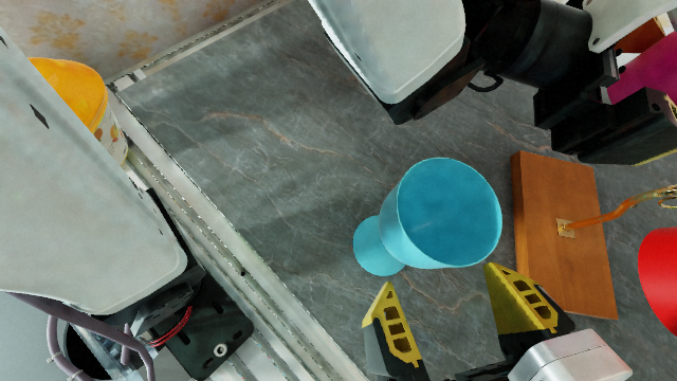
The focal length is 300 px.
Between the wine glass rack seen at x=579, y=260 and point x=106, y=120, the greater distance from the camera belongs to the wine glass rack seen at x=579, y=260.
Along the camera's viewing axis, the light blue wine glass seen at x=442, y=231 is 28.6 centimeters out.
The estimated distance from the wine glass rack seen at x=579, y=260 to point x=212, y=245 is 46.6 centimeters.
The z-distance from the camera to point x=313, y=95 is 42.7 centimeters.
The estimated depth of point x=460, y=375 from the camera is 23.7 centimeters.
